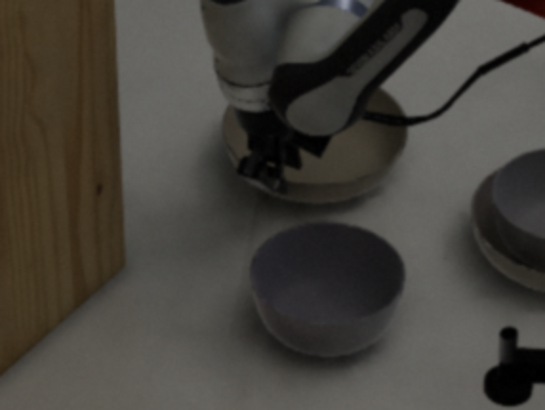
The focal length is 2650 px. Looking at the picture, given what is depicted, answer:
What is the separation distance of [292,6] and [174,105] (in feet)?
1.633

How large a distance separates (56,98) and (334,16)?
29.6 centimetres

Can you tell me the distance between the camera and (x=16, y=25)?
8.573ft

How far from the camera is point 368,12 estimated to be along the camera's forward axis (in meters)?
2.629

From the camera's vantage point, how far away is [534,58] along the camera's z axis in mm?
3294

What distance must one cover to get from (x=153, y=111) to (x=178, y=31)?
16.6 cm

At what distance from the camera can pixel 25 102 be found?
2.679m

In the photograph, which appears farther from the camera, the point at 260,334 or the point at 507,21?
the point at 507,21

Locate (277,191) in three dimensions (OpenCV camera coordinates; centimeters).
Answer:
(0.5, -1.5, 301.1)

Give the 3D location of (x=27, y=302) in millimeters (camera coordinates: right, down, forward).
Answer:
(-260, 103, 2830)

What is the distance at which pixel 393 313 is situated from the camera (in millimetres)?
2848

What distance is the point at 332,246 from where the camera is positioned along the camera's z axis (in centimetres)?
294.0

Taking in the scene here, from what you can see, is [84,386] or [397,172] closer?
[84,386]

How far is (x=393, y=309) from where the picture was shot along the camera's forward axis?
9.316 feet

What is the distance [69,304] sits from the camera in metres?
2.906

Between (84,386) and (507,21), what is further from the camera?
(507,21)

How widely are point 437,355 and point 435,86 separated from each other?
48.4cm

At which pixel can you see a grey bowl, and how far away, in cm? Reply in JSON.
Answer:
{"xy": [544, 210], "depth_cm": 304.5}
